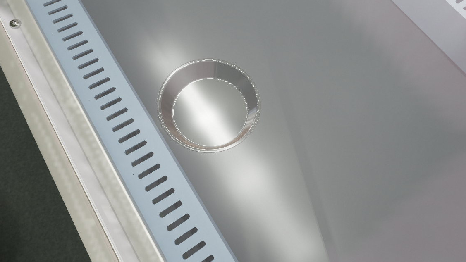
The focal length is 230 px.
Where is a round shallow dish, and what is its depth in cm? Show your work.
Location: (187, 113)
Edges: (156, 105), (260, 105)
Span in the image = 260 - 156 = 104 px
Real span ~ 7.5 cm
Depth = focal length * real span / span in the image = 230 * 7.5 / 104 = 16.6 cm
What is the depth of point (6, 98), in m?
0.962
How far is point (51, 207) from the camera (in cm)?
85.4
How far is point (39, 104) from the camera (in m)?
0.179
